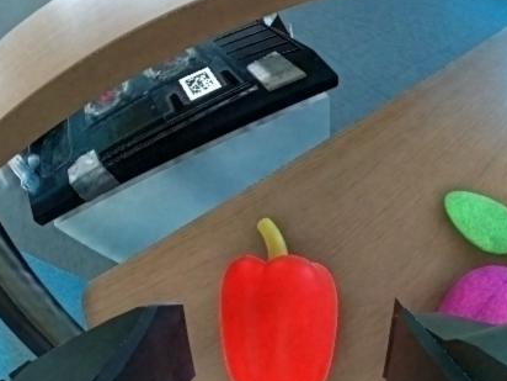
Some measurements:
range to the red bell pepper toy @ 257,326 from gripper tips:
2.7 centimetres
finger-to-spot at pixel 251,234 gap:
9.0 centimetres
